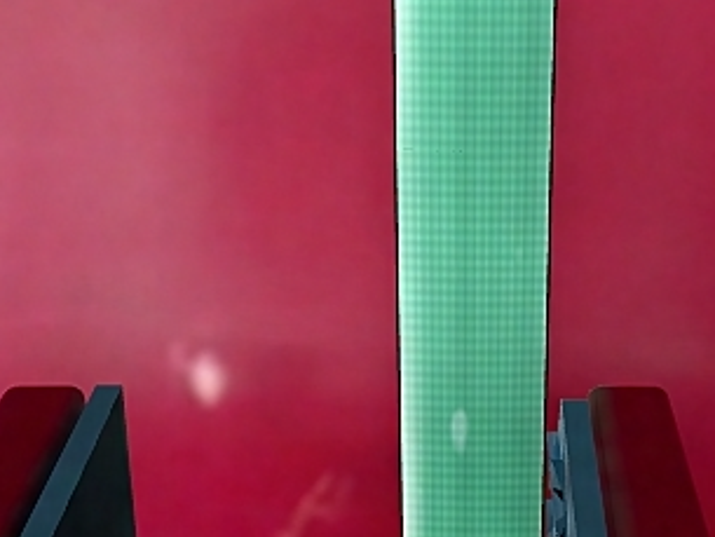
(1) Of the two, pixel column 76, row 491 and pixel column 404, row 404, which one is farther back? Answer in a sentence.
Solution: Pixel column 404, row 404 sits farther back.
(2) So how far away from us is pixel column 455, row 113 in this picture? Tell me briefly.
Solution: 14.3 centimeters or so.
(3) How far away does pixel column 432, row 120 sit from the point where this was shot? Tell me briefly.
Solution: Maybe 14.4 centimeters.
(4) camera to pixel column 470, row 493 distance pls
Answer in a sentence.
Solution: It's about 16.1 centimeters away.
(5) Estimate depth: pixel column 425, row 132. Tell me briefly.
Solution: Close to 14.4 centimeters.
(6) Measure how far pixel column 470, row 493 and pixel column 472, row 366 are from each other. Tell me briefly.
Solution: Approximately 1.5 centimeters.
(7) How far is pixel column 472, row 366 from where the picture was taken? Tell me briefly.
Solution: Roughly 15.4 centimeters from the viewpoint.
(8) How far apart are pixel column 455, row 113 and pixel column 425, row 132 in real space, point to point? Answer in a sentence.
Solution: My estimate is 0.4 centimeters.
